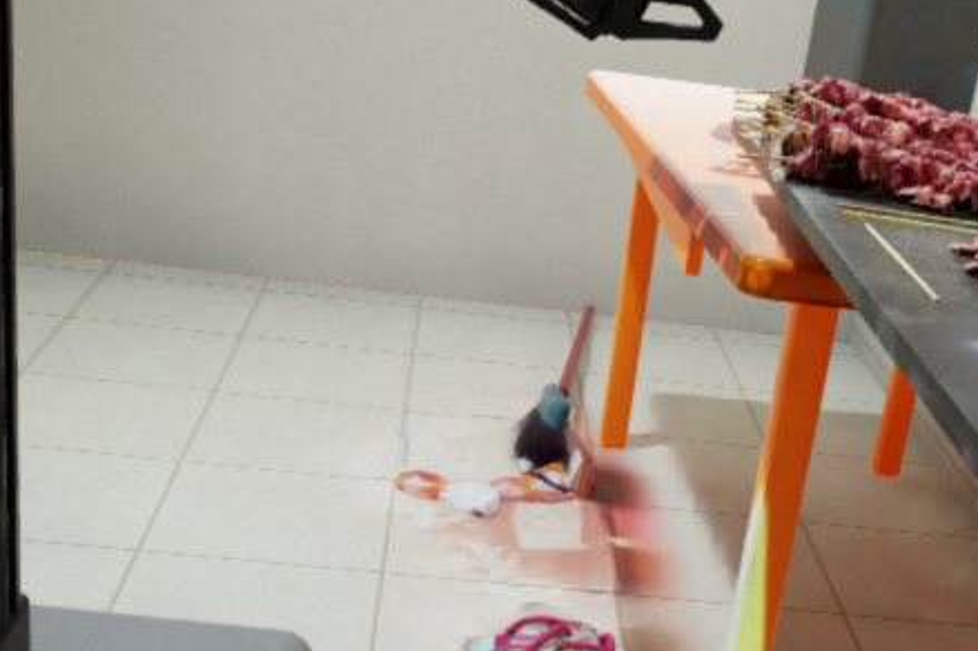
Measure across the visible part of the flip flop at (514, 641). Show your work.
Physical size ~ 18.9 cm
Endpoints: (467, 648), (596, 631)
Size in the image = sqrt((596 - 467)**2 + (648 - 631)**2) = 130 px
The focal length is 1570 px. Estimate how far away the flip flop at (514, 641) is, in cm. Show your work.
Depth = focal length * physical size / size in the image = 1570 * 18.9 / 130 = 228.3 cm
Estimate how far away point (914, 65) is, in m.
2.552
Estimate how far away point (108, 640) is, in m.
1.698
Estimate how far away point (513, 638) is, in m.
2.200
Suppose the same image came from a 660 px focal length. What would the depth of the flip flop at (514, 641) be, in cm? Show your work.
Depth = focal length * physical size / size in the image = 660 * 18.9 / 130 = 96.0 cm
